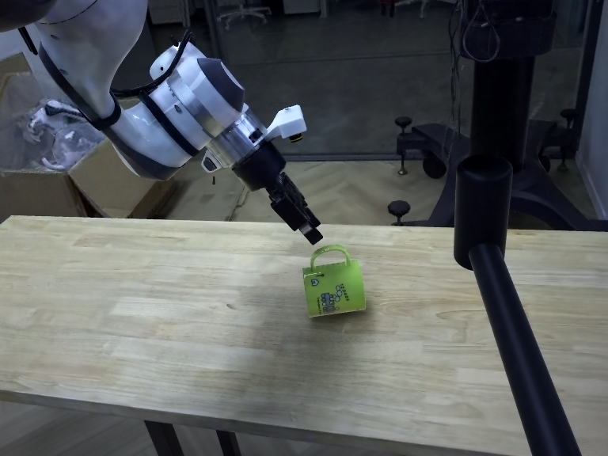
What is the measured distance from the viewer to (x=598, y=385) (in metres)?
0.767

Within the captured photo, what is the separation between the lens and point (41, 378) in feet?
2.979

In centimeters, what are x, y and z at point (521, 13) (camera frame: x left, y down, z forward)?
(-68.0, -67.2, 172.9)

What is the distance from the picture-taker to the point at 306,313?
0.961 meters

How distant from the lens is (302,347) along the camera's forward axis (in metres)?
0.894

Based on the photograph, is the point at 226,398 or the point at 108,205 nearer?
the point at 226,398

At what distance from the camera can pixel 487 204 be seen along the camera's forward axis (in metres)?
0.323

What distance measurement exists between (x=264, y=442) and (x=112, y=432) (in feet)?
1.535

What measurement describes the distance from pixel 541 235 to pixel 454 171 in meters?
1.168

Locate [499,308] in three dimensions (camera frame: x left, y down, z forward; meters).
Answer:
(-0.104, 0.043, 0.294)

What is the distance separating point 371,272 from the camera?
1035mm

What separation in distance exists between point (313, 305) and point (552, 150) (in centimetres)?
199.3

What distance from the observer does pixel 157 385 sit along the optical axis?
2.837 feet

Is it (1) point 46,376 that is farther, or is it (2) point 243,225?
(2) point 243,225

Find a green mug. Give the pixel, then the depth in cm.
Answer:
(322, 293), 90.1 cm

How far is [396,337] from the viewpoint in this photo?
34.99 inches

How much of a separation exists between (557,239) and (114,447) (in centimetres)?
132.7

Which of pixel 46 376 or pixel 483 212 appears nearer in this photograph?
pixel 483 212
